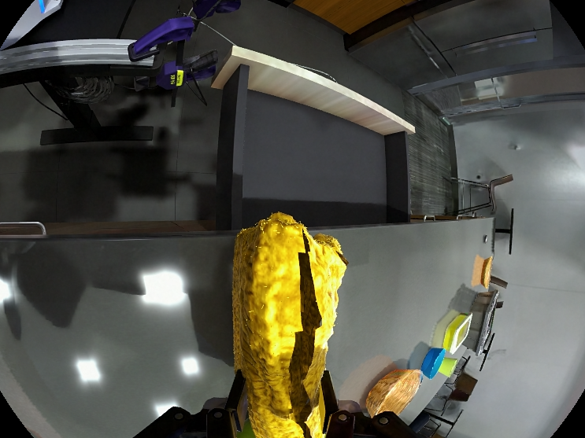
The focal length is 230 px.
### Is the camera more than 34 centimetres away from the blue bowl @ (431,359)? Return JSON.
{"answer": true}

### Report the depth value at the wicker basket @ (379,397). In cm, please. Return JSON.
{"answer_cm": 36.5}

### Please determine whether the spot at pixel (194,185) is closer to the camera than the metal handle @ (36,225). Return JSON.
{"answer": false}

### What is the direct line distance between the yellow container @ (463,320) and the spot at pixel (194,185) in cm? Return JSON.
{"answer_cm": 135.2}

